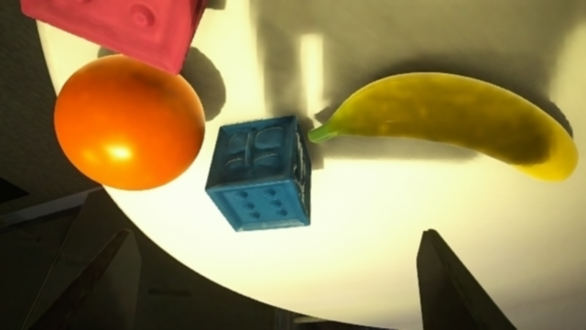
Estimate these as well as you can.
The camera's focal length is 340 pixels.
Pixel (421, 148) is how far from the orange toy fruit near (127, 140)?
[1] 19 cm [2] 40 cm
[1]
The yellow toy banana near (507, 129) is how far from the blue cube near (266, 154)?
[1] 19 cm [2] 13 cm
[2]
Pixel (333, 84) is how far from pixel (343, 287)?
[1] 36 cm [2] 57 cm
[1]
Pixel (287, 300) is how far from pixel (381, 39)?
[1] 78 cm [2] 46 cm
[2]
